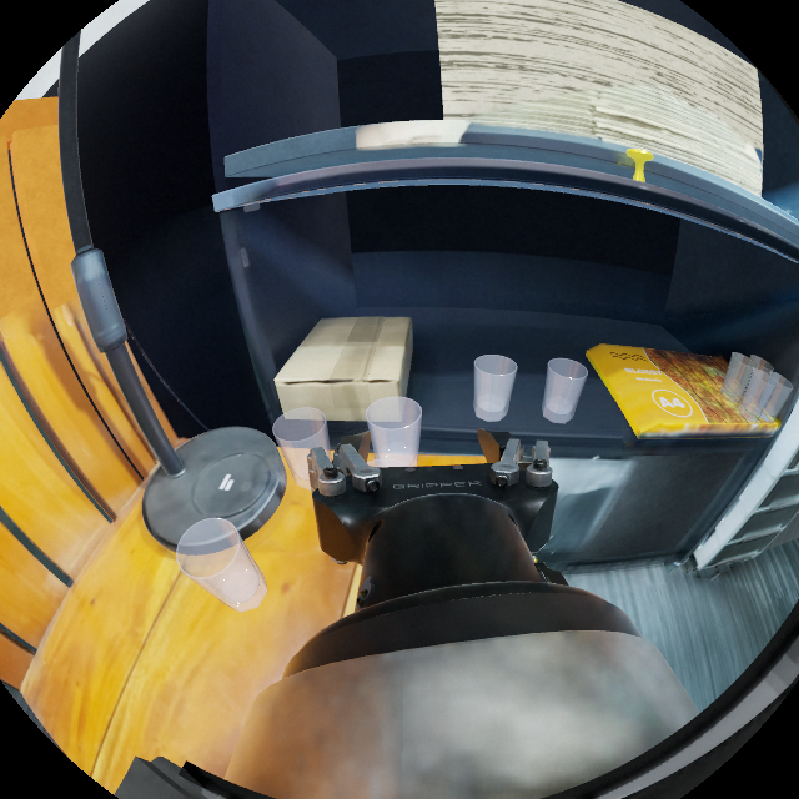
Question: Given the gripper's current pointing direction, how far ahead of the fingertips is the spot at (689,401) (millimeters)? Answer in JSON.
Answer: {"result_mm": 139}

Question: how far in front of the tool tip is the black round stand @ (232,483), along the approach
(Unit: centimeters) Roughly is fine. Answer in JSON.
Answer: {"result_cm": 4}

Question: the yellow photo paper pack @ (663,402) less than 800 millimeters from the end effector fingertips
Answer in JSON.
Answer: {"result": true}

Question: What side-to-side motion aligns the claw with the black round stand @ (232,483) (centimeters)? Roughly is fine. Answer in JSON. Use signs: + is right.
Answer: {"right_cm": -18}

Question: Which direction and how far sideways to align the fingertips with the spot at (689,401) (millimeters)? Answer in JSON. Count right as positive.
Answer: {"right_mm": 403}

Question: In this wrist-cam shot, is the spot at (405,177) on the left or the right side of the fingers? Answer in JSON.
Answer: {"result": "left"}

